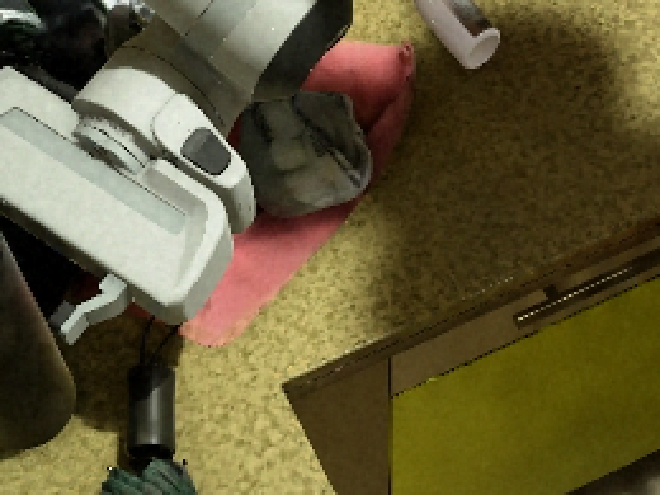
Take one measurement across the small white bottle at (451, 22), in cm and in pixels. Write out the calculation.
Actual span ≈ 3.5 cm
Edge pixels: (436, 35), (474, 3)
Apparent span = √((474 − 436)² + (35 − 3)²) = 50 px
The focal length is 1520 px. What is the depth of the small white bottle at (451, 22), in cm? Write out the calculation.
Distance from the camera = focal length × actual span / apparent span = 1520 × 3.5 / 50 = 106.4 cm
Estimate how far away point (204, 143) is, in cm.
91.2
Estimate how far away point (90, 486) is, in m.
1.009
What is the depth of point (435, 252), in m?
1.063
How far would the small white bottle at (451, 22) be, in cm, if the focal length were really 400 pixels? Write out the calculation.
Distance from the camera = focal length × actual span / apparent span = 400 × 3.5 / 50 = 28.0 cm
